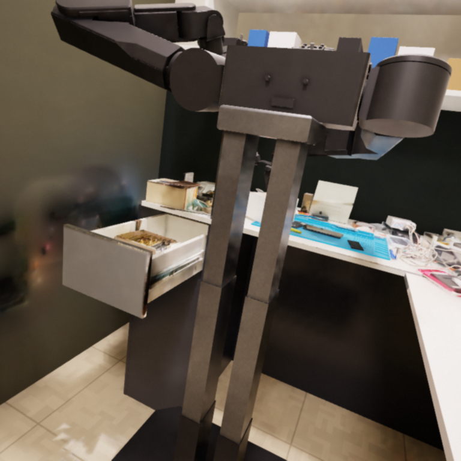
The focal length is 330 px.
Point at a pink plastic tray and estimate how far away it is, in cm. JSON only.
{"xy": [427, 271], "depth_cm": 92.0}
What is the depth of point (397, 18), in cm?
132.9
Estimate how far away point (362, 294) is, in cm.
148.0
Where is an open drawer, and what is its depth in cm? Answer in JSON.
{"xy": [125, 290], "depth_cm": 90.3}
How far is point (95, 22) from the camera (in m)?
0.737
